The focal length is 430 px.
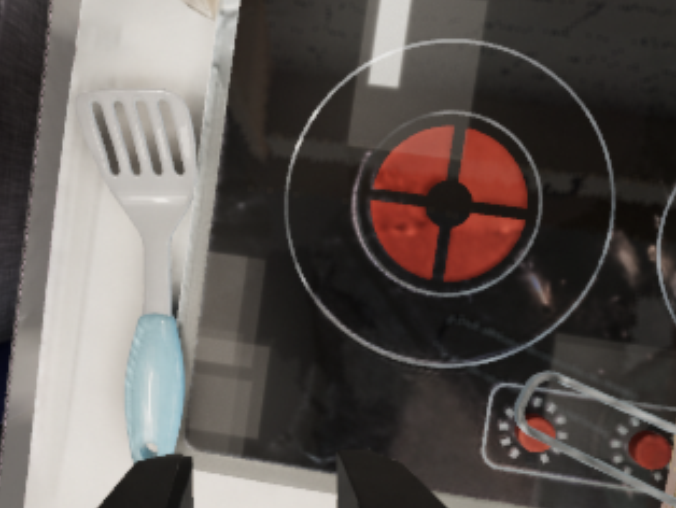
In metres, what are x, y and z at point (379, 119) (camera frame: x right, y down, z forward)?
(0.013, -0.045, 0.144)

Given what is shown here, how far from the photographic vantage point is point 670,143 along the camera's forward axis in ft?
0.51

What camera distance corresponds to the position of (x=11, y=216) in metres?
0.22

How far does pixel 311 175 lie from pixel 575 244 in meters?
0.09

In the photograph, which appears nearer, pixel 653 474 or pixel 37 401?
pixel 37 401

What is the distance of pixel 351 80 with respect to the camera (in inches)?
5.58

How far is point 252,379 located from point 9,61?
215mm

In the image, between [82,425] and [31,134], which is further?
[31,134]

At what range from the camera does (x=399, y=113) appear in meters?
0.14

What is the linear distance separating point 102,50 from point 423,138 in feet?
0.37

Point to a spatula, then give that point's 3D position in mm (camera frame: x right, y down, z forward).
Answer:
(164, 209), at (-60, -15, 140)

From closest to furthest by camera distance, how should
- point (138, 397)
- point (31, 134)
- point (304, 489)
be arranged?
point (138, 397), point (304, 489), point (31, 134)

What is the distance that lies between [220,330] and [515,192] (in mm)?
108

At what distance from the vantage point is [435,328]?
0.15 m

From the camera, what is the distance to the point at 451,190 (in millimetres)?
149

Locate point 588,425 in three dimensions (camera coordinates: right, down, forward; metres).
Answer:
(0.080, 0.056, 0.162)

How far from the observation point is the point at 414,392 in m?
0.15

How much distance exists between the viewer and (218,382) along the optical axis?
145 millimetres
